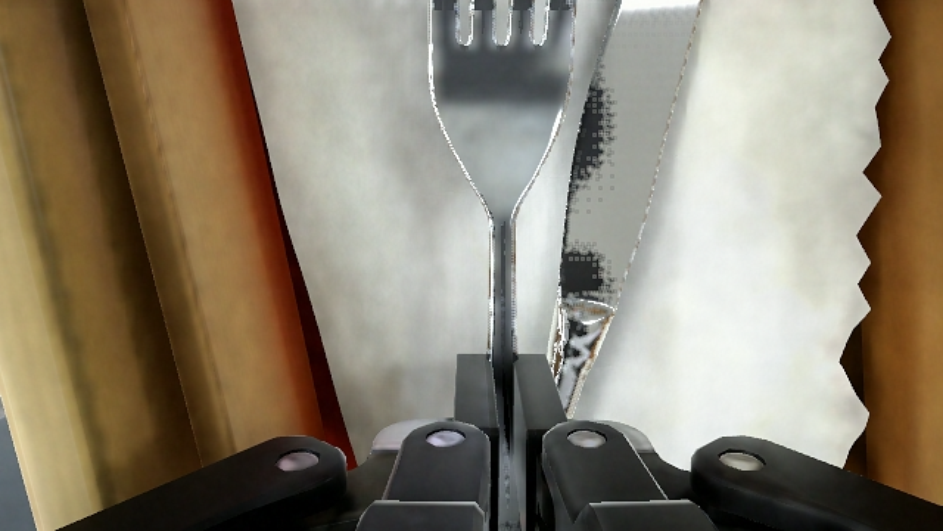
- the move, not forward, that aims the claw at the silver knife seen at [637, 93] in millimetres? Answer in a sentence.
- Move 31 millimeters right and 62 millimeters up.
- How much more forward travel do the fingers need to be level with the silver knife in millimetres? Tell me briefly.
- Around 24 millimeters to go.
